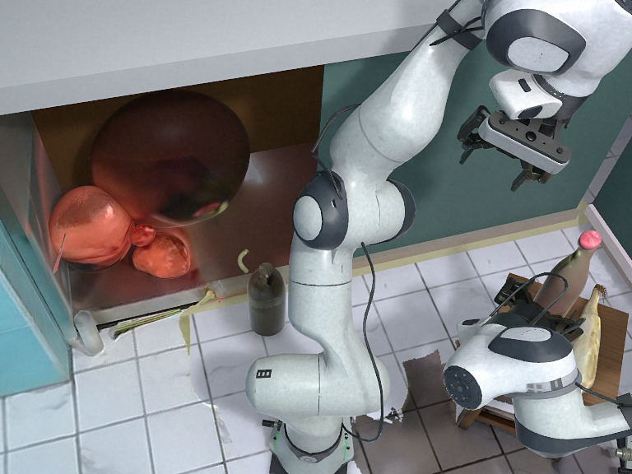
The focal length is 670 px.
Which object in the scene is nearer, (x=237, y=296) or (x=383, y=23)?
(x=383, y=23)

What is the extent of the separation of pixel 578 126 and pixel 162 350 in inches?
43.35

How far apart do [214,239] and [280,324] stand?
0.28 meters

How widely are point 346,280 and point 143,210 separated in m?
0.61

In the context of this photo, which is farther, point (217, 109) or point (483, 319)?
point (217, 109)

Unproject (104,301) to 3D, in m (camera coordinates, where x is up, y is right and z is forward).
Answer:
(-0.153, -0.502, 1.581)

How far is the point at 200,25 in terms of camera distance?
1.08 m

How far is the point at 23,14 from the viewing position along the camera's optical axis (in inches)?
42.46

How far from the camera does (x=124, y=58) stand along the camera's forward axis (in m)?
1.03

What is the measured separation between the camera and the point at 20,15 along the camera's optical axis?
107.7 centimetres

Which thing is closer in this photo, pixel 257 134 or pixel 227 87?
pixel 227 87

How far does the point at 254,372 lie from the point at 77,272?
0.69 m

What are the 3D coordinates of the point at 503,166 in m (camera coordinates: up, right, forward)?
(0.164, 0.437, 1.558)

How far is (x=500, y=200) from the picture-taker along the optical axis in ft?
5.48

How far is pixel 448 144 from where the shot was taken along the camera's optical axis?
56.37 inches

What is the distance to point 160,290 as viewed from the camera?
5.273ft

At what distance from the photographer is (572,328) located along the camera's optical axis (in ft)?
3.44
